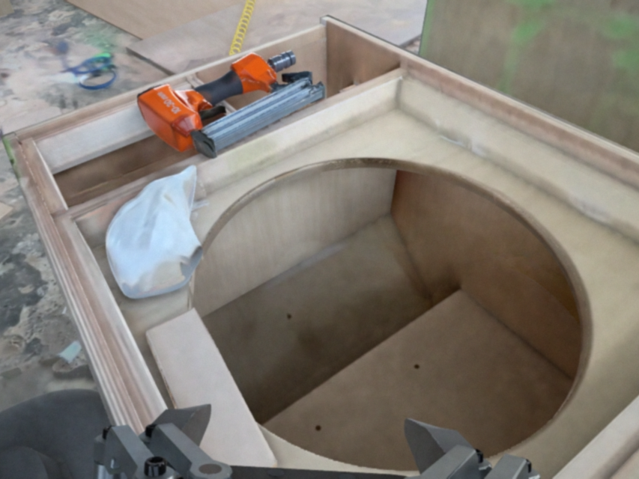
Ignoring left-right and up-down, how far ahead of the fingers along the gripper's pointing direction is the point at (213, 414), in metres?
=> 0.166 metres.
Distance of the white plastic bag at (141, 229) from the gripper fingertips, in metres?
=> 0.338 metres.
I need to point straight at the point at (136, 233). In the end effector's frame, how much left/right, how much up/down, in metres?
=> Left: 0.184 metres, up: 0.111 metres.
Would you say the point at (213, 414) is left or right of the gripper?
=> Left.
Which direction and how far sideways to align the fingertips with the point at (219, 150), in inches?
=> Left: 4.3 inches.
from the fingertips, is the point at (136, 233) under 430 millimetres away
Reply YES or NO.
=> YES.
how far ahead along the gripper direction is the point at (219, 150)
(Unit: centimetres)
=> 35.5 centimetres.
